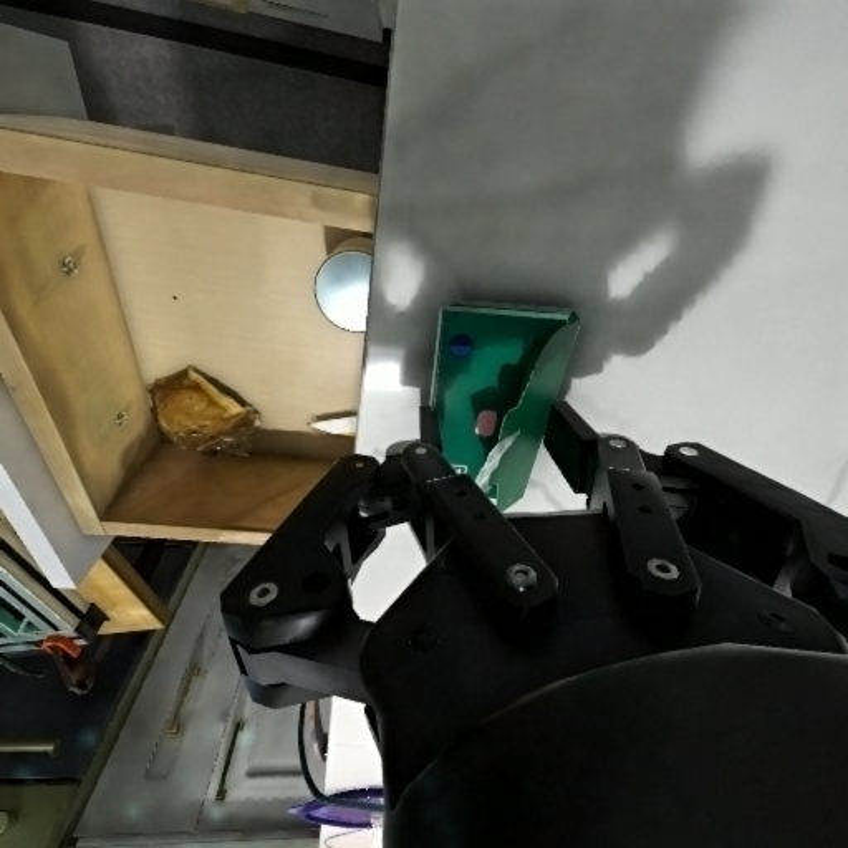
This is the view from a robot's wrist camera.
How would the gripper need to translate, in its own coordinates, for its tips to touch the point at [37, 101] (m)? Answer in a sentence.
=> In gripper coordinates, the offset from the fingertips to the point at [37, 101] is 0.271 m to the left, 0.150 m up and 0.171 m forward.
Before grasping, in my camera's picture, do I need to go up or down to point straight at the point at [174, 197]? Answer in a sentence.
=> In the camera picture, the jaws need to travel toward the point at [174, 197] by going up.
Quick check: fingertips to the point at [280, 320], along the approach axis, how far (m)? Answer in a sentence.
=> Ignoring sideways offset, the point at [280, 320] is ahead of the fingertips along the gripper's axis by 0.198 m.
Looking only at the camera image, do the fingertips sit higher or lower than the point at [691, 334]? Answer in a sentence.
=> In the camera image, the fingertips appear lower than the point at [691, 334].
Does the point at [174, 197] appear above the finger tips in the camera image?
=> Yes.
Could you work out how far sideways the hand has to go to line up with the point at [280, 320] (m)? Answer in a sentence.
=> The TCP must translate sideways to align with the point at [280, 320], by 0.147 m to the left.
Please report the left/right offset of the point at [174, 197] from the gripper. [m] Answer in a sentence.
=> Lining my fingers up with the point at [174, 197] takes a sideways move of 0.150 m to the left.
